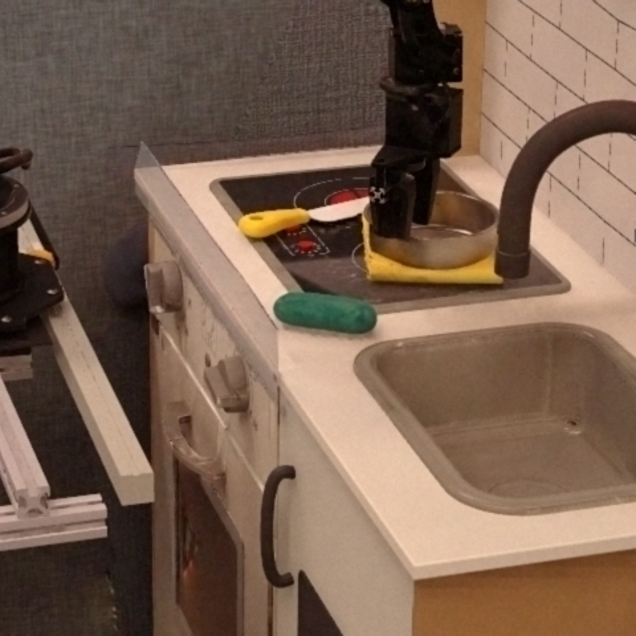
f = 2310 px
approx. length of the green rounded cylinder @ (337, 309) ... 0.07 m
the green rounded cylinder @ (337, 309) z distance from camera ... 1.55 m
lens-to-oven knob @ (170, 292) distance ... 1.78 m
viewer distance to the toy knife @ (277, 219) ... 1.72 m
